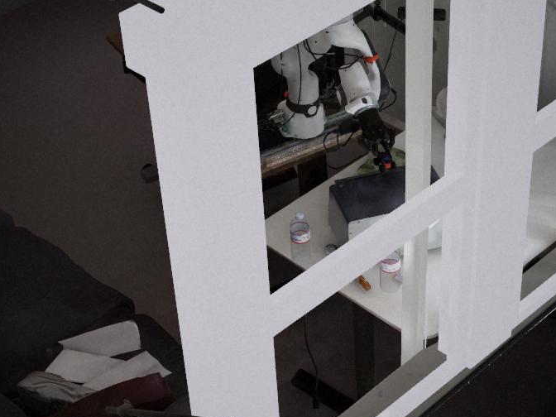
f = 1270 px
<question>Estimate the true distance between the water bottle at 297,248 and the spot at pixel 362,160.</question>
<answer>0.6 m</answer>
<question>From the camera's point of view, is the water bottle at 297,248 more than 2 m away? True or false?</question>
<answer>true</answer>
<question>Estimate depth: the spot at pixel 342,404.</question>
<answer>4.6 m</answer>
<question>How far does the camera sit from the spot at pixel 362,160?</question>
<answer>4.6 m</answer>
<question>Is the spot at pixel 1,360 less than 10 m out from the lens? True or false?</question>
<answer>true</answer>
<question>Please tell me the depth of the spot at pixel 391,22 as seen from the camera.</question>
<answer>4.7 m</answer>
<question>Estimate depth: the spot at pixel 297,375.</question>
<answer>4.8 m</answer>
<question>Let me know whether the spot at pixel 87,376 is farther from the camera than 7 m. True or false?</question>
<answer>false</answer>
